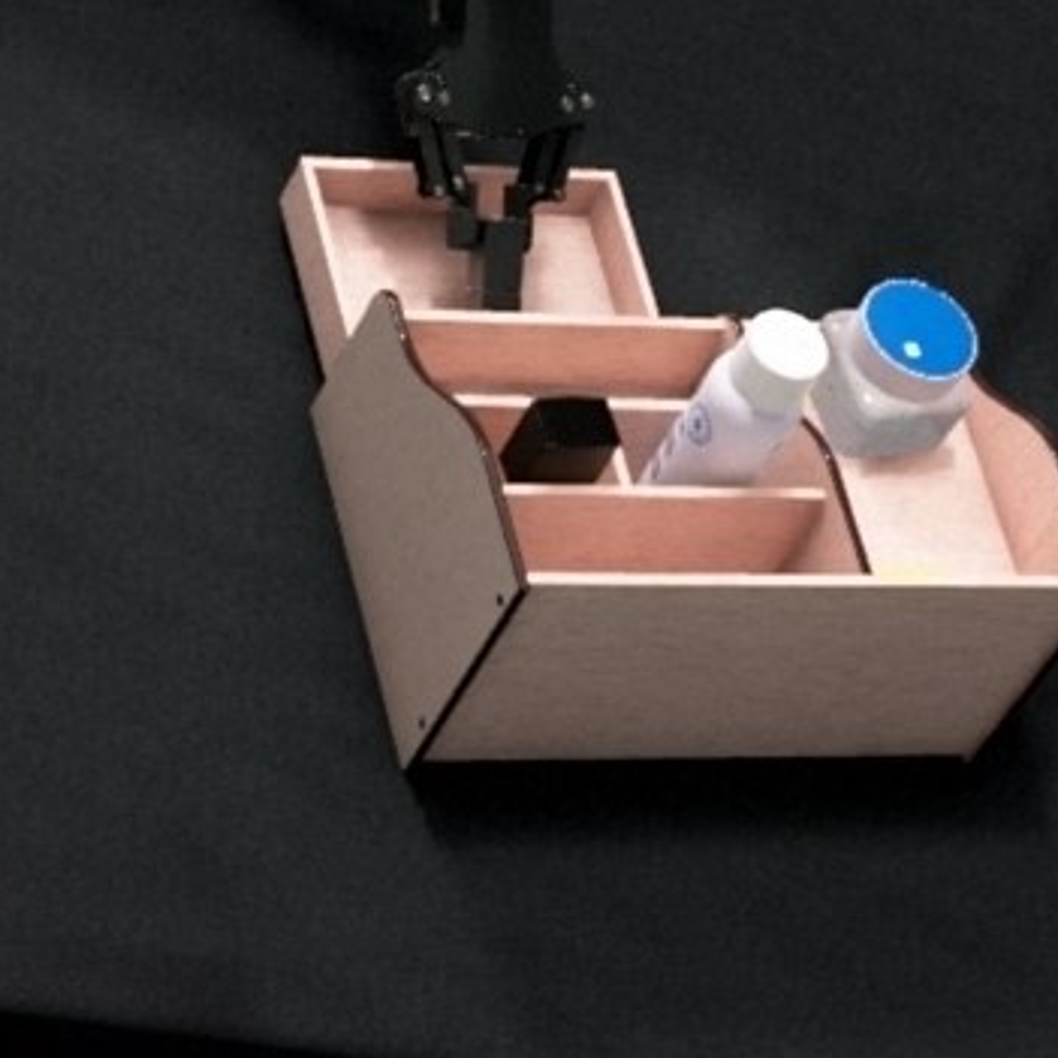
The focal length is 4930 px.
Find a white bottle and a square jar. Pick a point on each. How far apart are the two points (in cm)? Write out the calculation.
White bottle: pixel (730, 447), depth ≈ 206.7 cm
Square jar: pixel (899, 426), depth ≈ 215.6 cm
Difference in the image plane ≈ 7.7 cm
Depth difference = 215.6 − 206.7 = 8.9 cm
Distance = √(difference in the image plane² + depth difference²) = √(7.7² + 8.9²) = 11.8 cm
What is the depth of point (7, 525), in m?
2.087
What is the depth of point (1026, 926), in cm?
216.0
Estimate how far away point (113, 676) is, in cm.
205.9
